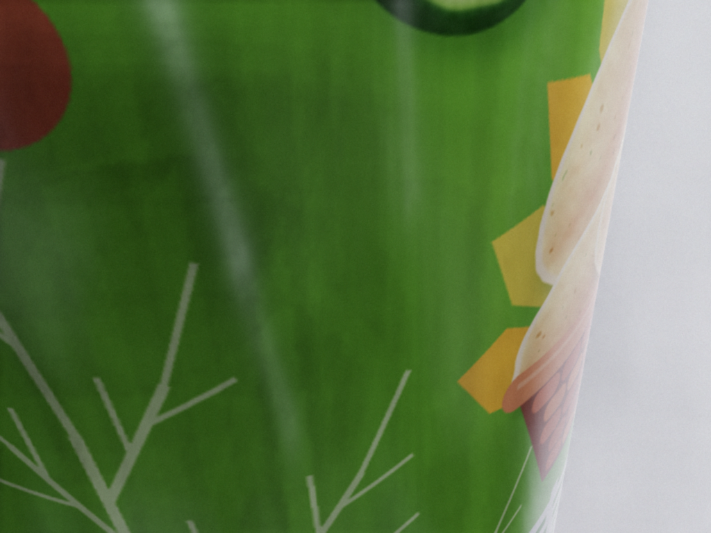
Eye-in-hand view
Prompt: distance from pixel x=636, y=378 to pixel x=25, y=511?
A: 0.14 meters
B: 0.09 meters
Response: A

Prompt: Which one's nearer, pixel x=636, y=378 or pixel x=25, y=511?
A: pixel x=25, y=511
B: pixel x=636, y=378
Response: A

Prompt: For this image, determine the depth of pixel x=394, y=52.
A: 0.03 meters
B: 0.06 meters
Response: A

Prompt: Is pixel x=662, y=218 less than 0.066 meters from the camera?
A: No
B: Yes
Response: A

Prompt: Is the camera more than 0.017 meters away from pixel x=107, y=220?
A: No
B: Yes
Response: B

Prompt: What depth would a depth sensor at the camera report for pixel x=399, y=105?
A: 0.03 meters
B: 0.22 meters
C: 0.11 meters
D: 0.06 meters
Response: A

